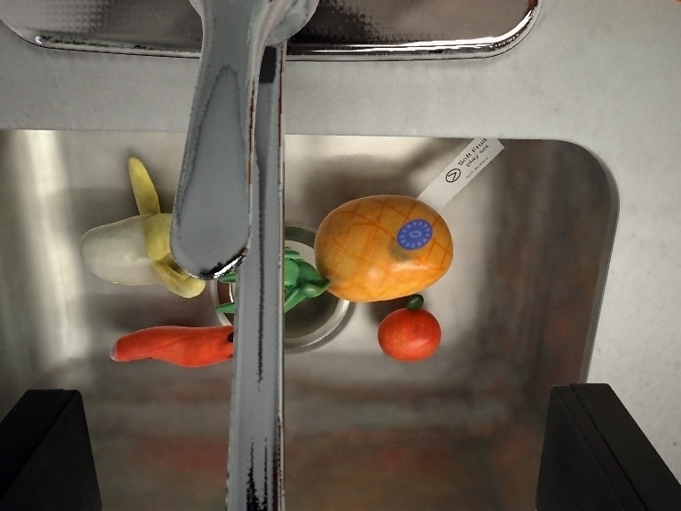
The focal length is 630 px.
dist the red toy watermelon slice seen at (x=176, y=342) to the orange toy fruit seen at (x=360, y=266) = 16 cm
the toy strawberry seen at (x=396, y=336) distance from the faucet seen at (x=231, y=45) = 36 cm
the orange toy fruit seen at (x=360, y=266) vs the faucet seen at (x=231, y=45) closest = the faucet
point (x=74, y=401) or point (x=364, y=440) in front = point (x=74, y=401)
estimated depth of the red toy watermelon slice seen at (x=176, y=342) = 48 cm
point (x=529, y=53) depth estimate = 31 cm
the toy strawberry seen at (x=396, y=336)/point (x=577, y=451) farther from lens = the toy strawberry seen at (x=396, y=336)
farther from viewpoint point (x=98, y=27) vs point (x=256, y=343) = point (x=98, y=27)
